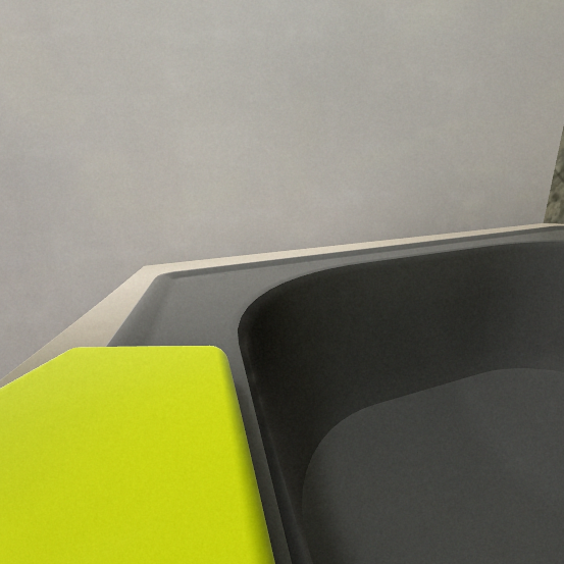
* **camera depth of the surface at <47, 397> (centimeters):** 6.9
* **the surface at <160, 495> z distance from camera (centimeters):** 3.9
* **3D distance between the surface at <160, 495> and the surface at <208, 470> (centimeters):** 0.6
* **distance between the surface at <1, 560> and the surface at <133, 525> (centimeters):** 1.4
